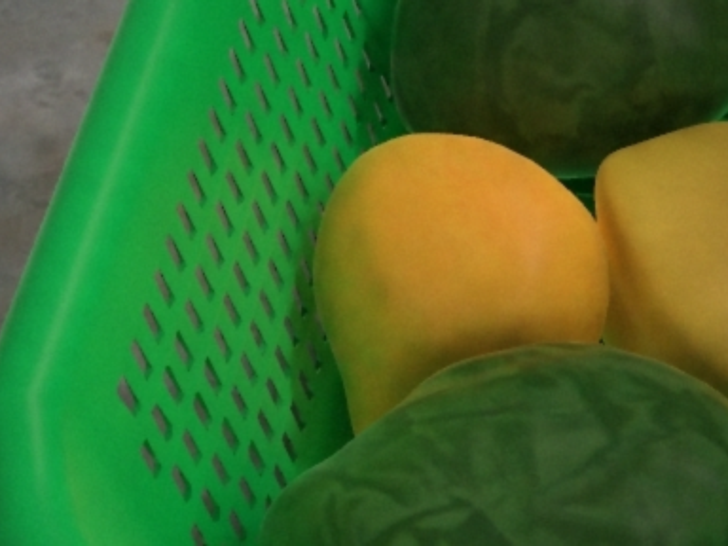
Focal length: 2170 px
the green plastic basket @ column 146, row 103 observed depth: 13.9 inches
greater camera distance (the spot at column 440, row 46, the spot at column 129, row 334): The spot at column 440, row 46
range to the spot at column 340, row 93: 17.0 inches
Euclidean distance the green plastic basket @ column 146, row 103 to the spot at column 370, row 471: 2.7 inches
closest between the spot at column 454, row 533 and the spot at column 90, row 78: The spot at column 454, row 533
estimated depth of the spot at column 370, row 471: 13.8 inches
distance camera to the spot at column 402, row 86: 17.3 inches
